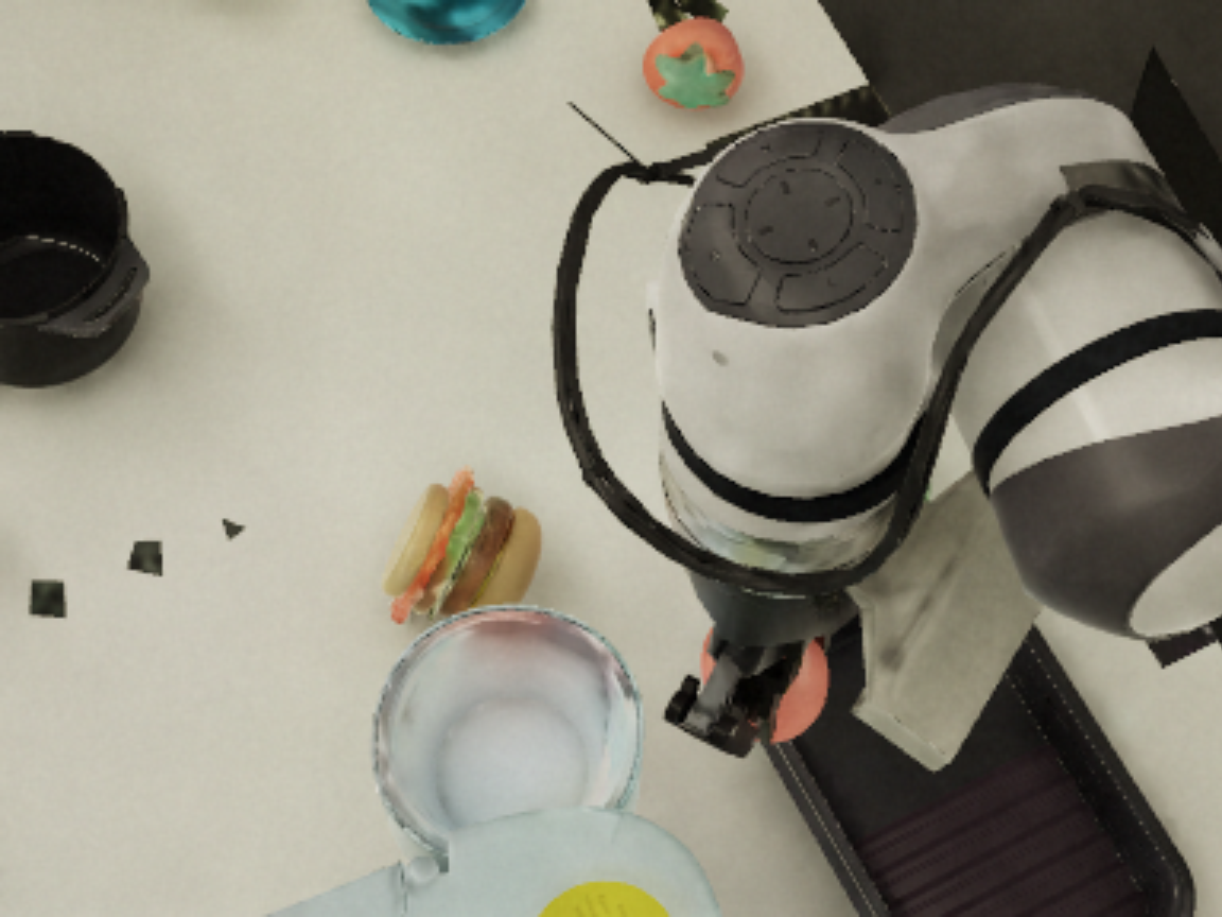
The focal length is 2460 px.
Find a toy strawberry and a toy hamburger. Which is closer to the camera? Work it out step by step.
Toy strawberry: pixel (685, 74), depth ≈ 137.9 cm
Toy hamburger: pixel (447, 546), depth ≈ 120.0 cm
Compare the depths: 120.0 < 137.9
Closer to the camera: toy hamburger
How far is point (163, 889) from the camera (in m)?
1.188
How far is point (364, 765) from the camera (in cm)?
122.3
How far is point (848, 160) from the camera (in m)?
0.723
